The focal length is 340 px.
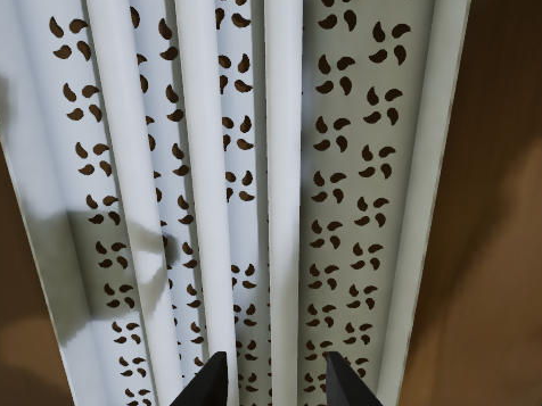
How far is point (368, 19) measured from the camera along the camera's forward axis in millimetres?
163

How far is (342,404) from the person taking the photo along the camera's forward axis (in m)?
0.077

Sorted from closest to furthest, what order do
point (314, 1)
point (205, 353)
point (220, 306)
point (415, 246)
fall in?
1. point (314, 1)
2. point (415, 246)
3. point (220, 306)
4. point (205, 353)

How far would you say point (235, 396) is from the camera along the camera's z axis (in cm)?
23.3

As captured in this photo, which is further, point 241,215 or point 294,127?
point 241,215

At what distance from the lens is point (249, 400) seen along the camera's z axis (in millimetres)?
252

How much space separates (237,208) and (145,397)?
6.46 inches

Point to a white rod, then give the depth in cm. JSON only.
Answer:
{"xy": [284, 146], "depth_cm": 16.9}

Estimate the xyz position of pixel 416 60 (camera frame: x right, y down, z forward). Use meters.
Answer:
(0.072, -0.071, 0.169)

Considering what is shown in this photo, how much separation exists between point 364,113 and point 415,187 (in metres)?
0.048

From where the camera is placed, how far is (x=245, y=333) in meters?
0.231

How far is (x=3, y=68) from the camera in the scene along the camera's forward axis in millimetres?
157

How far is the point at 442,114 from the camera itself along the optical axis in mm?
152

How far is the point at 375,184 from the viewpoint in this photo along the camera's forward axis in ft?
0.630

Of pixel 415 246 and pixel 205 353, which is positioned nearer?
pixel 415 246

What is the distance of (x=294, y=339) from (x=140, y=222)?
0.116m

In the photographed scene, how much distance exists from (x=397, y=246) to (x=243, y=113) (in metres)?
0.119

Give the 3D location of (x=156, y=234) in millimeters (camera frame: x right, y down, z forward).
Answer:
(-63, 18, 193)
